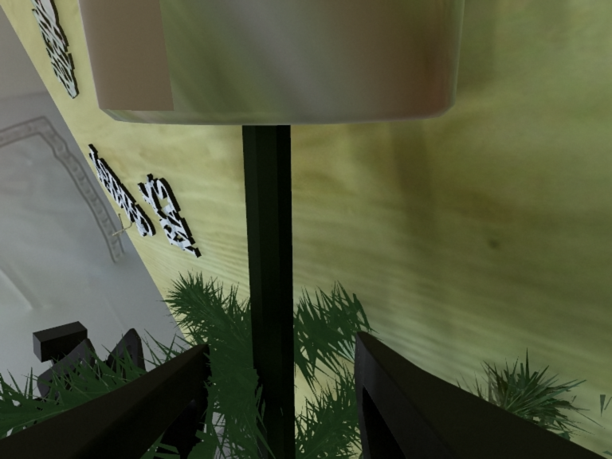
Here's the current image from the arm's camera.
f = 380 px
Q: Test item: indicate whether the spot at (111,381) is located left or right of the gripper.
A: left
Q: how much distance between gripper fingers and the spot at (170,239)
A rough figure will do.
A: 28 centimeters
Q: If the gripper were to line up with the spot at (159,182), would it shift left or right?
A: left
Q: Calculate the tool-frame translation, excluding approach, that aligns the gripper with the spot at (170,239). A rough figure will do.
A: left 12 centimeters, down 5 centimeters
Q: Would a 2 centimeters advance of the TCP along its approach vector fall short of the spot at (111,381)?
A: no
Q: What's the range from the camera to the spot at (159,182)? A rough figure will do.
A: 30 centimeters
